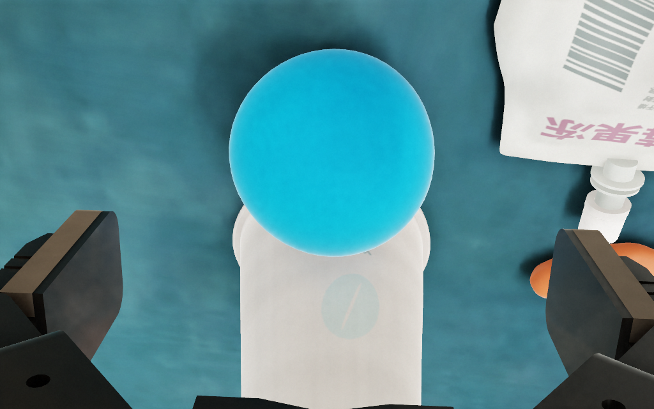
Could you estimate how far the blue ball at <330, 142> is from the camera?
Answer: 0.202m
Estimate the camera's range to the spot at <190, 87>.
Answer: 0.254m
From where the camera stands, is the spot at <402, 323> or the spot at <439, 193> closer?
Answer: the spot at <402, 323>
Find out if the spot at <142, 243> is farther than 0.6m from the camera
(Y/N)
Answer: N
